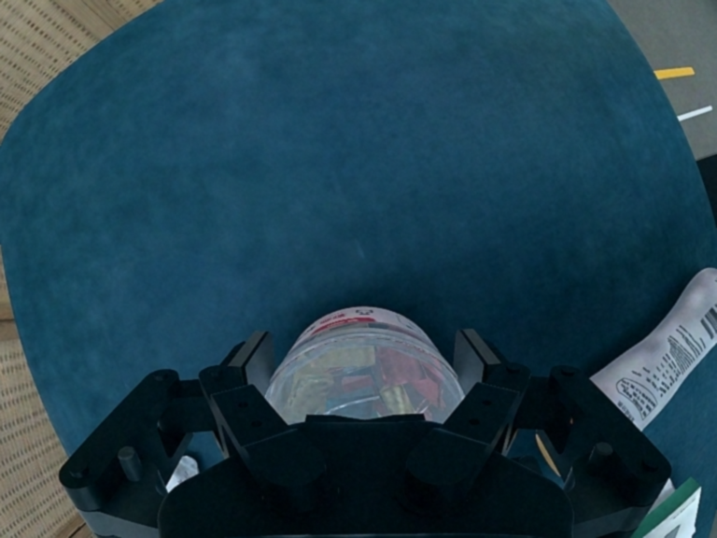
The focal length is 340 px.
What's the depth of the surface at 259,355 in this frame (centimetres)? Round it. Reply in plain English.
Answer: Approximately 12 cm.
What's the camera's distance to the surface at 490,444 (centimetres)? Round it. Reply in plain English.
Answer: The surface at 490,444 sits about 6 cm away.
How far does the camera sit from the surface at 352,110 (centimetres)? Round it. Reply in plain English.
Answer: 21 cm from the camera.
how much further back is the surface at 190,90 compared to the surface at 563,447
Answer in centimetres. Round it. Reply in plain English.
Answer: Around 13 cm, I think.
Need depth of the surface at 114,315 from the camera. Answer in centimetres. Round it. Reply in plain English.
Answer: Around 21 cm.
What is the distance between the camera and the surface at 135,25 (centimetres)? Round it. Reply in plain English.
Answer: It's about 22 cm away.
